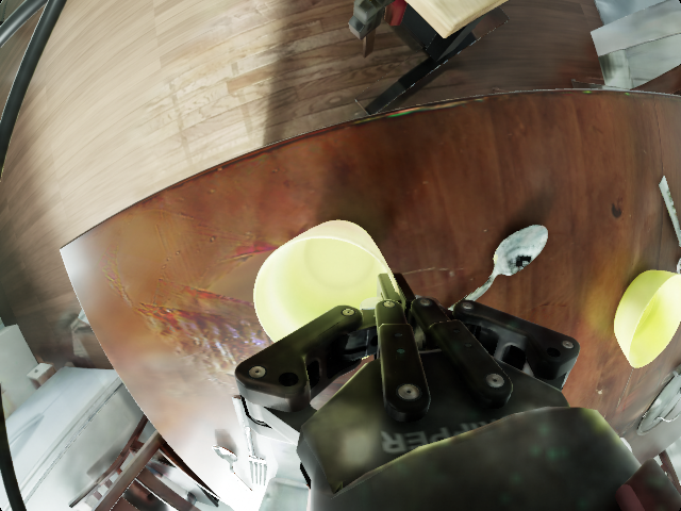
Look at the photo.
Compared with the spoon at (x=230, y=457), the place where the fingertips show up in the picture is higher.
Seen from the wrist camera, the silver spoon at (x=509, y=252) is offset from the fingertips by 11.7 cm to the right.
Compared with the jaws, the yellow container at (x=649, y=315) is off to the right.
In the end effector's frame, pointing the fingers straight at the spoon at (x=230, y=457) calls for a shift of 19.5 cm to the left and 33.2 cm down.
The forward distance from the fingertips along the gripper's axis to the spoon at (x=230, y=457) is 8.3 cm.
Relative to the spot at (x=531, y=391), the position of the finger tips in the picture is higher.
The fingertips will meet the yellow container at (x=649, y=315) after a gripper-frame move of 37.7 cm to the right, 7.3 cm down and 2.1 cm forward.
